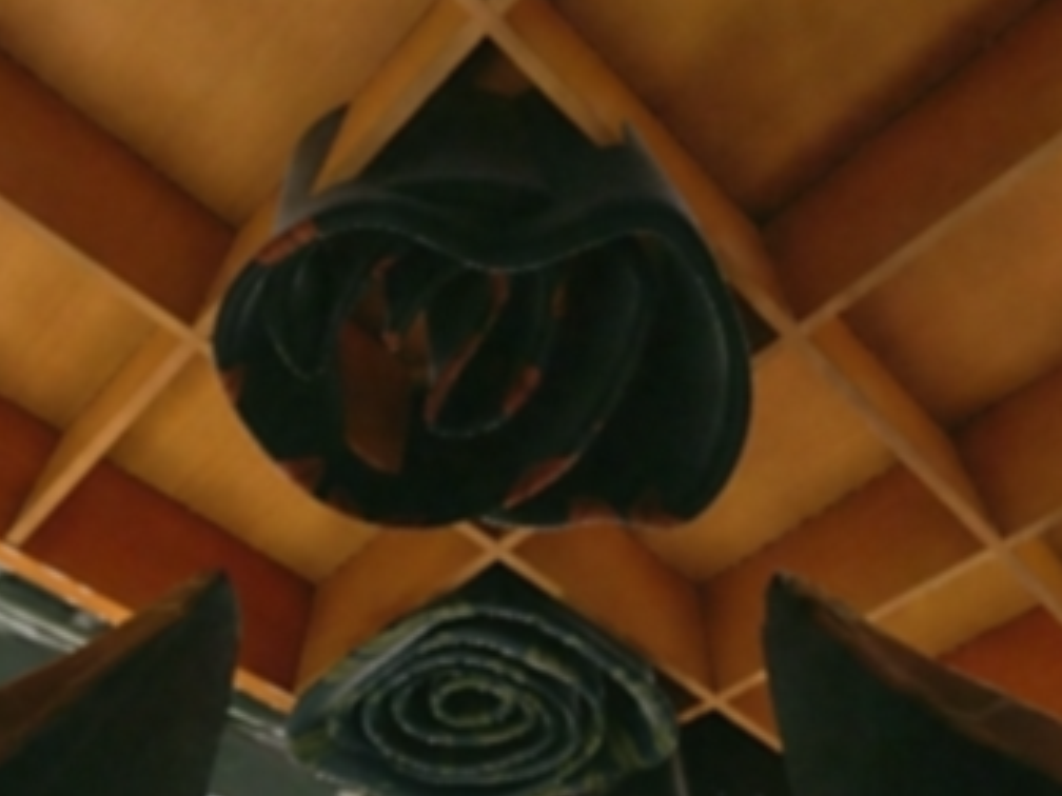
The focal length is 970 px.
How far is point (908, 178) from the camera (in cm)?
19.3
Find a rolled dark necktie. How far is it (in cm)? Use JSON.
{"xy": [646, 386], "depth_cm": 20.6}
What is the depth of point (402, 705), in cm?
27.6
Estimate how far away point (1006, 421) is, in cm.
25.2
